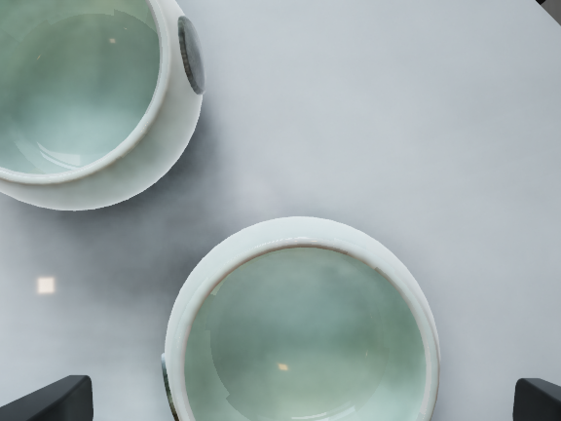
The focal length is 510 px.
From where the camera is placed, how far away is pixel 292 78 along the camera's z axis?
0.15 metres

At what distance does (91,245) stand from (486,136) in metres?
0.12

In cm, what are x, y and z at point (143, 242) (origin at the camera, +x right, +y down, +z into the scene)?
(-4.1, 0.9, 15.0)

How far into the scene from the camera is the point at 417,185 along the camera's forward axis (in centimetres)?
15.3

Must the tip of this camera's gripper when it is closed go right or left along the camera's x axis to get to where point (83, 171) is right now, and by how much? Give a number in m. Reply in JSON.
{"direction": "left", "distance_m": 0.048}

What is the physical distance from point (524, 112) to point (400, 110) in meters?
0.04

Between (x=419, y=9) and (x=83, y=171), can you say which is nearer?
(x=83, y=171)

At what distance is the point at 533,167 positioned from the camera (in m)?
0.15

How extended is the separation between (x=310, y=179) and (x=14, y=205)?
8.9 centimetres

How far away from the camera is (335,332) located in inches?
5.76

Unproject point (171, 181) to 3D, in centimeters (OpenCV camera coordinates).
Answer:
(-3.2, -0.9, 15.1)

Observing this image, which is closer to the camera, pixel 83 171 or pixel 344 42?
pixel 83 171

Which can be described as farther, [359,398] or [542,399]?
[359,398]

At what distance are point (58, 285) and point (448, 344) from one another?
116 mm

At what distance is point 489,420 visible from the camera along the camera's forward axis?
15.0 cm

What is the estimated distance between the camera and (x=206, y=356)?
14.0 cm

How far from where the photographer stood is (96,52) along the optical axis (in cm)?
14.8

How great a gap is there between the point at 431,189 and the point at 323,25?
0.06 metres

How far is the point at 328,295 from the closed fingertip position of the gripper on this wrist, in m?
0.04

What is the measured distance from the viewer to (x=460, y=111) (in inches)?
6.07

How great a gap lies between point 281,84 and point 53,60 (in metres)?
0.07

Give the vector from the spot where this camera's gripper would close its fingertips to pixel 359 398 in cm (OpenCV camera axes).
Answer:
(1.7, 1.2, 3.6)

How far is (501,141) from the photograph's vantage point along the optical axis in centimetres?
15.4

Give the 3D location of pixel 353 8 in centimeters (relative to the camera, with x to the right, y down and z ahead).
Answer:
(2.2, -6.1, 15.5)
